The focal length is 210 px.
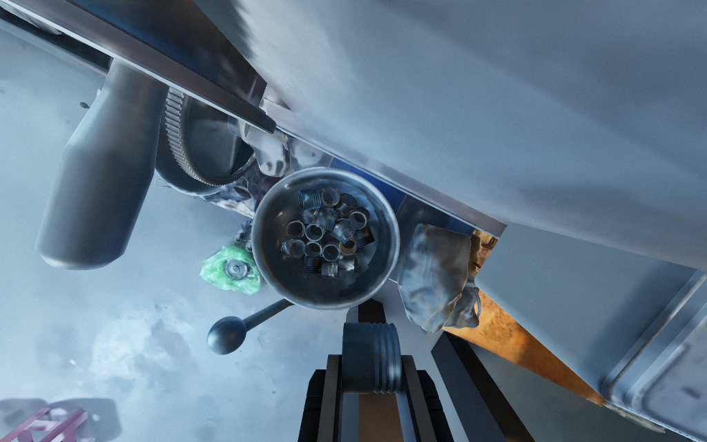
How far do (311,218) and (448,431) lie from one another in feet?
0.89

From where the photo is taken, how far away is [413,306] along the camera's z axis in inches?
11.86

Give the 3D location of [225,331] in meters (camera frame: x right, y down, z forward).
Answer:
(-0.150, 0.130, 0.248)

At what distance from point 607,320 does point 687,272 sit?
0.04 m

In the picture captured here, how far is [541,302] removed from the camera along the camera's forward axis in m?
0.15

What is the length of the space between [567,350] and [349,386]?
0.14 m

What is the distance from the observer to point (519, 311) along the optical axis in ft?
0.54

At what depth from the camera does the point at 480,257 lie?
55.4 cm

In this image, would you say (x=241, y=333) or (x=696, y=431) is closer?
(x=696, y=431)

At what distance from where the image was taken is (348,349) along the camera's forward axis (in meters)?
0.09

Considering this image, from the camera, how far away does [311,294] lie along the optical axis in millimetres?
313

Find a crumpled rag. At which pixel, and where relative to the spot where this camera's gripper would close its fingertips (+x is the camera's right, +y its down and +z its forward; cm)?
[440, 265], offset (10.5, -1.4, 18.1)

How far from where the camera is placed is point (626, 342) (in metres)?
0.11

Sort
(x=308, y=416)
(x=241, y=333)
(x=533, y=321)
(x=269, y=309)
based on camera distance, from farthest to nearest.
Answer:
(x=269, y=309) > (x=241, y=333) > (x=533, y=321) > (x=308, y=416)

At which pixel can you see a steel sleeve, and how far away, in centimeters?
(382,370), 8.8 centimeters

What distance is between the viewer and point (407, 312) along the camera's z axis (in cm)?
31.3

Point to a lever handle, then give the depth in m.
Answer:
[221, 339], 0.244 m

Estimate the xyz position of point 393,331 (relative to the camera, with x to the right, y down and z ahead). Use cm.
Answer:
(1.8, 5.1, 9.8)

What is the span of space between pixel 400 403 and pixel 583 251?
0.509ft

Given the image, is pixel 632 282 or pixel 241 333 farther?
pixel 241 333
